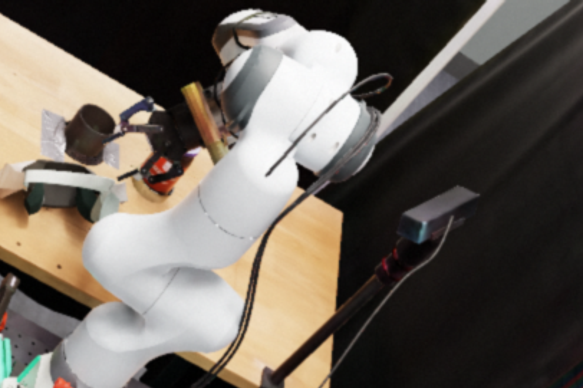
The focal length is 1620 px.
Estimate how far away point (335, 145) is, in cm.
210.1
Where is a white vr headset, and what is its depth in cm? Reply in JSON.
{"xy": [53, 193], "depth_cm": 282.6}
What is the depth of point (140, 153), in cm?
308.1
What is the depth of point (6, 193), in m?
2.776
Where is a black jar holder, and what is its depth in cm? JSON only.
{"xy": [76, 134], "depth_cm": 295.0}
